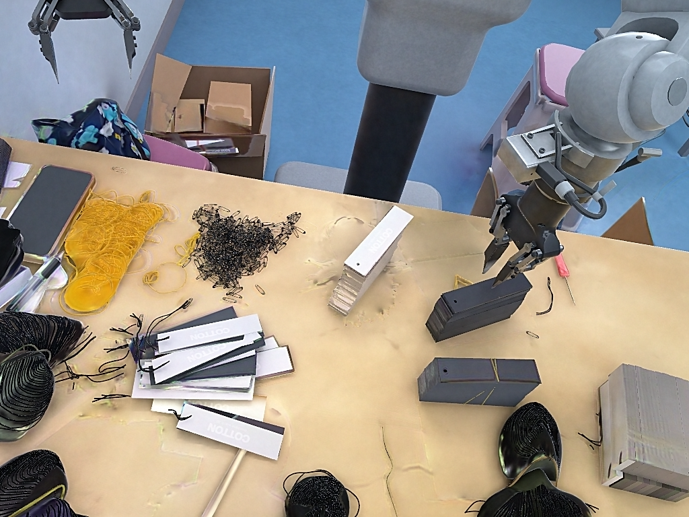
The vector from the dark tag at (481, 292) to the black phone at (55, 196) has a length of 601 millimeters.
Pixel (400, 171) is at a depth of 1217 millimeters.
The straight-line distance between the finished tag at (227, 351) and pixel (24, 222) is 333 millimeters.
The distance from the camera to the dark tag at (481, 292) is 773 millimeters.
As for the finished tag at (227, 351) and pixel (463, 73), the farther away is pixel (463, 73).
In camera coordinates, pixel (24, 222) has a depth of 788 millimeters.
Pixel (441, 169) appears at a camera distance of 2127 millimeters.
